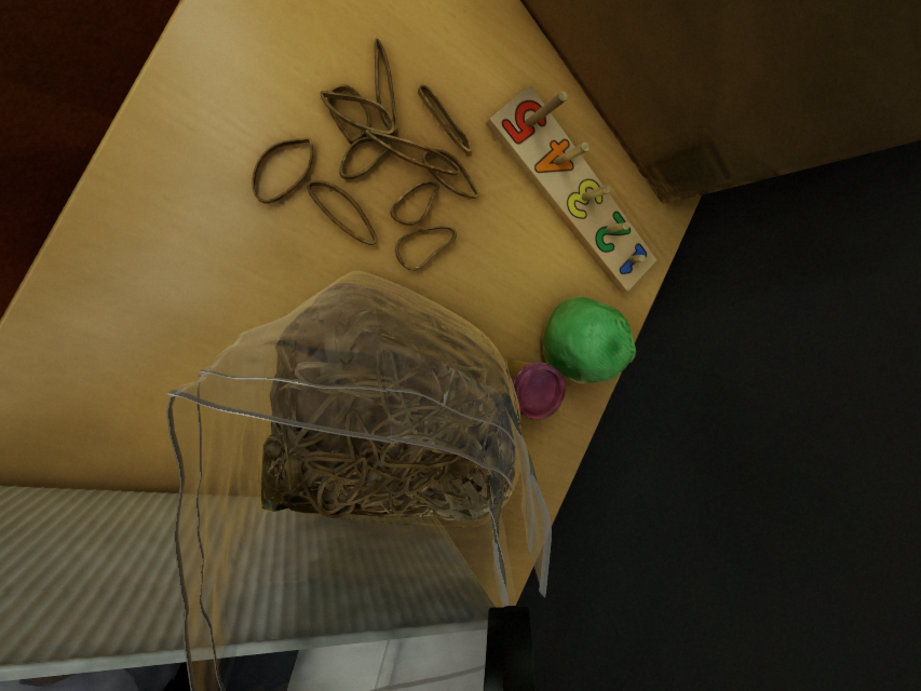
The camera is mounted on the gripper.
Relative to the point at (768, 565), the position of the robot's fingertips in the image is lower.
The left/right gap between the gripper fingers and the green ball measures 9 centimetres to the right.
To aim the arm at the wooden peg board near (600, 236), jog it 10 centimetres to the right and 14 centimetres up.
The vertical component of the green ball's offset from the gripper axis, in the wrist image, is 5 centimetres up.
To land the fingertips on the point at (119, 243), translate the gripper 25 centimetres to the left, 12 centimetres up and 17 centimetres forward.
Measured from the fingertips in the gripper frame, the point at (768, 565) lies 19 centimetres to the right, 10 centimetres down and 16 centimetres forward.
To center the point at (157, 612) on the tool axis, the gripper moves 16 centimetres to the left and 5 centimetres down.
